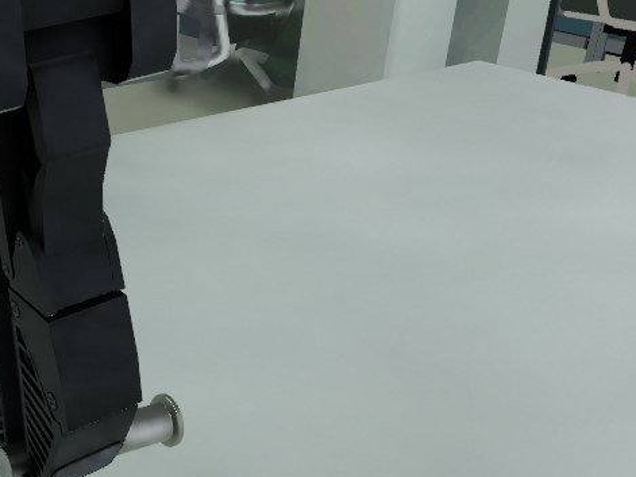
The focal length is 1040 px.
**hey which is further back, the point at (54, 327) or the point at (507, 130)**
The point at (507, 130).

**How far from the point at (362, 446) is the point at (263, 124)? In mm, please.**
About 527 mm.

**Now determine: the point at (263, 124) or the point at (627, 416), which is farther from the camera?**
The point at (263, 124).

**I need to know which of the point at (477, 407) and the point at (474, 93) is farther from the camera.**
The point at (474, 93).

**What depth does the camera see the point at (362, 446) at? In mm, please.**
About 460 mm.

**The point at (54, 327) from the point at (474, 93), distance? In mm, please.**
About 959 mm.

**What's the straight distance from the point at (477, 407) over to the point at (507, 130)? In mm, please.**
About 573 mm.

